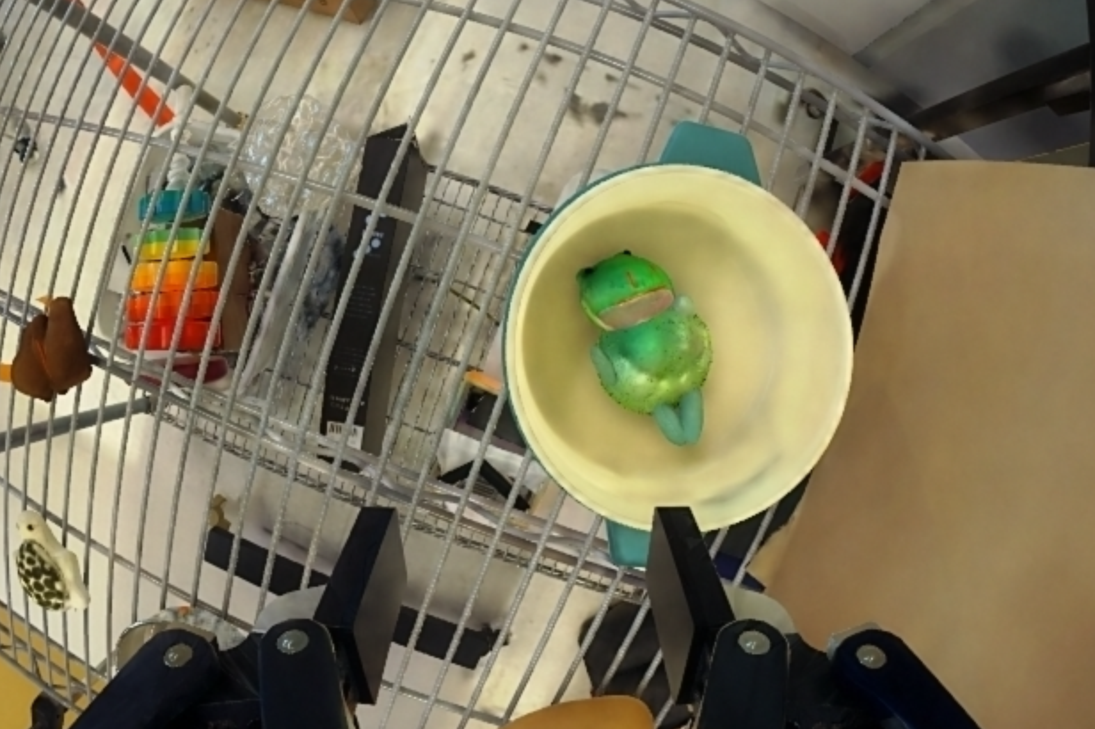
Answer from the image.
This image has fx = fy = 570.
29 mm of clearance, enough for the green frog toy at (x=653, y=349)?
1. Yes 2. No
2
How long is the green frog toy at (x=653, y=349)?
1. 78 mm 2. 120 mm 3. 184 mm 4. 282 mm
1
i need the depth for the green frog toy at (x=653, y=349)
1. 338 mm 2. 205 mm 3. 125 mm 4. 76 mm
2
